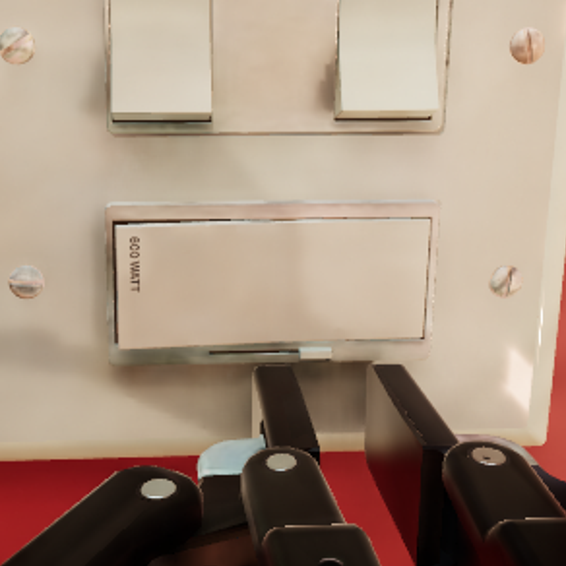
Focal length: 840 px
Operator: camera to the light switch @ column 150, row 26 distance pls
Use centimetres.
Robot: 14.7
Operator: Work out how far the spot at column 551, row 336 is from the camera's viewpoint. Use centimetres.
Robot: 18.1
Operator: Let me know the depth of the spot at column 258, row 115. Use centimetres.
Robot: 15.6
